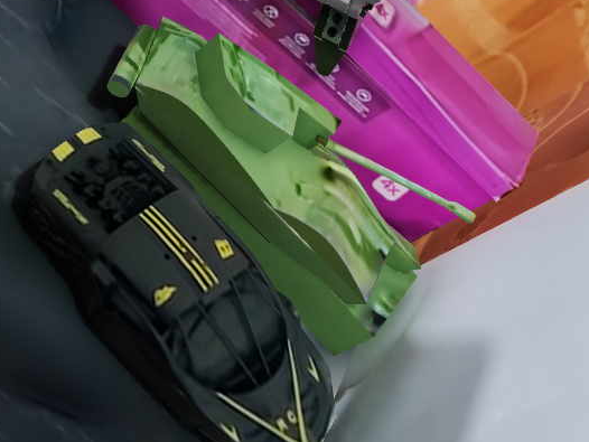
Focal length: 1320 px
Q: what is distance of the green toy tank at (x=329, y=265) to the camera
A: 71 cm
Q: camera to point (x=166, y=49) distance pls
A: 70 cm
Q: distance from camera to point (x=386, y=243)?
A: 73 cm
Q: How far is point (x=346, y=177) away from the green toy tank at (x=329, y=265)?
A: 5 cm
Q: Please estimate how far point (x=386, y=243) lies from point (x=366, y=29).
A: 12 cm
